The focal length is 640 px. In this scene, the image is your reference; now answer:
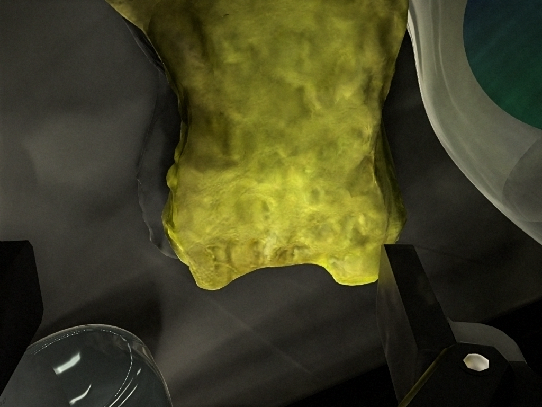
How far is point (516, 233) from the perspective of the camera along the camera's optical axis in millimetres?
214

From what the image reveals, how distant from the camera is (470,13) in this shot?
0.390 feet

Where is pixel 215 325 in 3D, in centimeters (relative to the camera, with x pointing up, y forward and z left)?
(-3.9, 20.7, 1.8)

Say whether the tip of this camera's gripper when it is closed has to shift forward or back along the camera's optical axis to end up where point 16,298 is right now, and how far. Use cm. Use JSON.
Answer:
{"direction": "back", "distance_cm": 2.2}

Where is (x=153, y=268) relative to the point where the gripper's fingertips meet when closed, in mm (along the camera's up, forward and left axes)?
(-7, 31, 20)

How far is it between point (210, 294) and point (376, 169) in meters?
0.072

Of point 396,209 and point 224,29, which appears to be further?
point 396,209

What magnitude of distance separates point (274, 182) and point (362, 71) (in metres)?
0.034

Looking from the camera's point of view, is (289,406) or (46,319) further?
(289,406)

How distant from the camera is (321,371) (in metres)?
0.233

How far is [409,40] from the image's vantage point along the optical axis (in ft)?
0.536

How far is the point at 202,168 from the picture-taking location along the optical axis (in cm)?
14.5

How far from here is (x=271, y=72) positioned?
13.8 cm

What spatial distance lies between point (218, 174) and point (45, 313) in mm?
78

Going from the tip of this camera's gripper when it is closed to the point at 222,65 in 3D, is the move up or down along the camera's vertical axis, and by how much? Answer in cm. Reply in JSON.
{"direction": "up", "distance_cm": 4.1}

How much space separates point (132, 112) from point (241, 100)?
0.033m

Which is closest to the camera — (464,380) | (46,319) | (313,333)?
(464,380)

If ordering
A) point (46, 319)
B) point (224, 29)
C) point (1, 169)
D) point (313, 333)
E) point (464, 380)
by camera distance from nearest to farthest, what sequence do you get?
point (464, 380), point (224, 29), point (1, 169), point (46, 319), point (313, 333)

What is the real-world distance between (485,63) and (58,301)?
136 mm

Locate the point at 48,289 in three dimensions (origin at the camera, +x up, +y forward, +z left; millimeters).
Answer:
(-24, 183, 64)

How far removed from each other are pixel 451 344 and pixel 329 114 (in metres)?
0.058

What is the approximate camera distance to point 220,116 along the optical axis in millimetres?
142

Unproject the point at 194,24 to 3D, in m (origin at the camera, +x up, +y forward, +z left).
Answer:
(0.035, 0.127, 0.015)

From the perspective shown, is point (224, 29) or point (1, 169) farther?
point (1, 169)

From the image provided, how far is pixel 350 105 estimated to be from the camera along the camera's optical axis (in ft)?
0.465

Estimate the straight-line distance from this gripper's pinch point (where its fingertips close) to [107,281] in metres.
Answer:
0.046

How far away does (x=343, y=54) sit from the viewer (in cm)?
13.8
